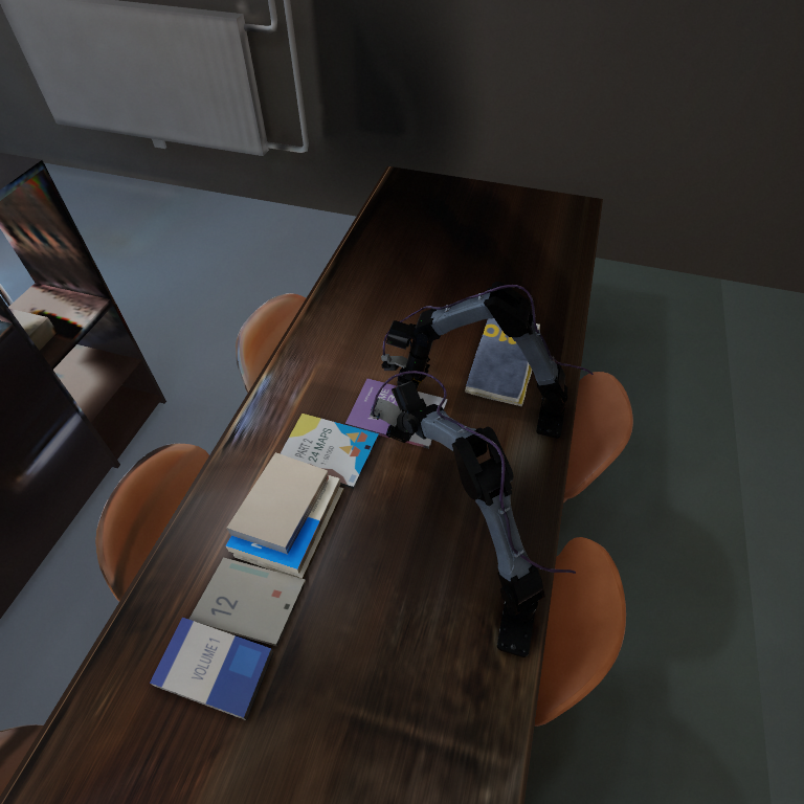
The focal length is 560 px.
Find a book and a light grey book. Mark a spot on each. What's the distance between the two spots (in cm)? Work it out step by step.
Book: pixel (318, 540), depth ~ 139.9 cm
Light grey book: pixel (237, 595), depth ~ 131.4 cm
Difference in the image plane ~ 20.8 cm
Depth difference = 139.9 - 131.4 = 8.5 cm
Distance = sqrt(difference in the image plane**2 + depth difference**2) = sqrt(20.8**2 + 8.5**2) = 22.5 cm
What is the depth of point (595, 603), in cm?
135.6
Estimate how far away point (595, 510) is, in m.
2.30
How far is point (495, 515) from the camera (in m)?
1.16
